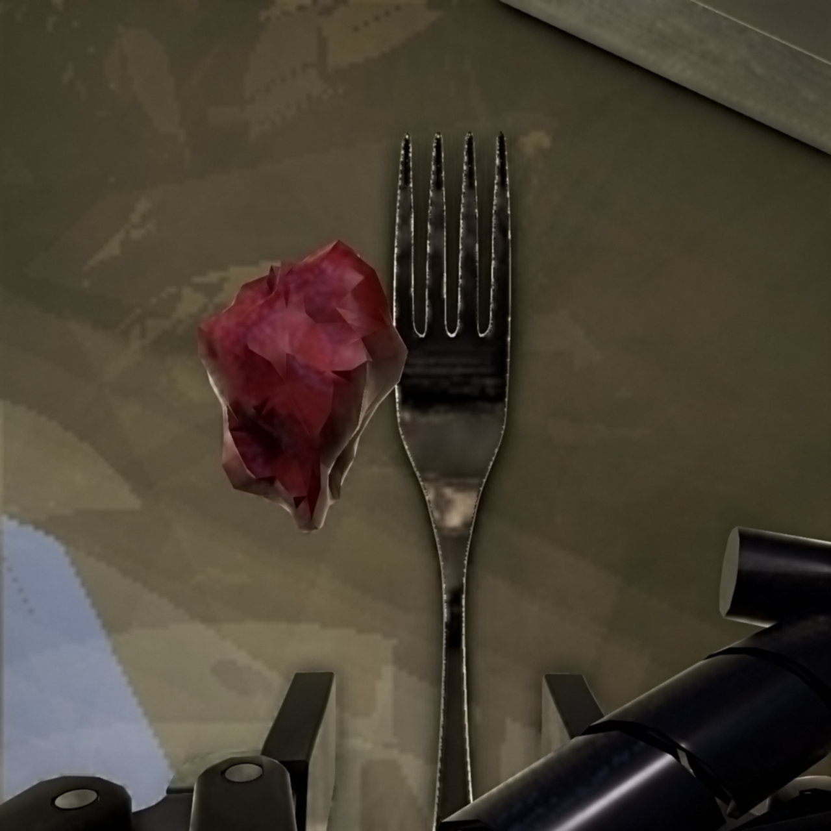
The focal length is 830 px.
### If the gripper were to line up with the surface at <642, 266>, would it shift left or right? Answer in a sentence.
Compared with the jaws, the surface at <642, 266> is off to the right.

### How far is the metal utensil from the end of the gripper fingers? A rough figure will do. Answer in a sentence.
The metal utensil lies roughly 0.06 metres from the fingertips.

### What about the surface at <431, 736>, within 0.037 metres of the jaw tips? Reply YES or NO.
YES

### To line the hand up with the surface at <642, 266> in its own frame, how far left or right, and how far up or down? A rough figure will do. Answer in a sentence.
Aligning the claw with the surface at <642, 266> in the gripper's own frame takes 0.04 metres right and 0.08 metres up.

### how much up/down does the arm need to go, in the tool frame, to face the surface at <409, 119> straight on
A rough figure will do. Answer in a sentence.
The up/down offset of the surface at <409, 119> from the tool axis, in the end effector's frame, is 0.11 metres up.

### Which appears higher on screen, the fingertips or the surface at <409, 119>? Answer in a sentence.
In the shot, the surface at <409, 119> appears higher than the fingertips.

